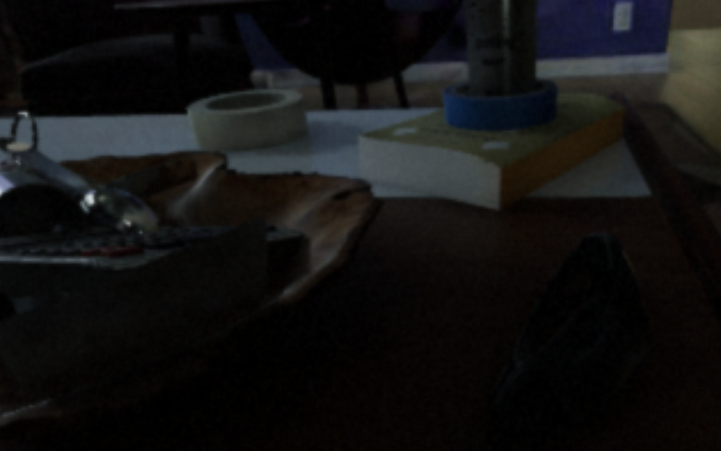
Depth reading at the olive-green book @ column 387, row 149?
478 millimetres
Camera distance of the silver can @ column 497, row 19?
468 millimetres
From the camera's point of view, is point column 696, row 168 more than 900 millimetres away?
yes
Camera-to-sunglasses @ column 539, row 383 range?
204 millimetres
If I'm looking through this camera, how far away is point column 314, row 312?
320 millimetres
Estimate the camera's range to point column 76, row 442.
248 millimetres
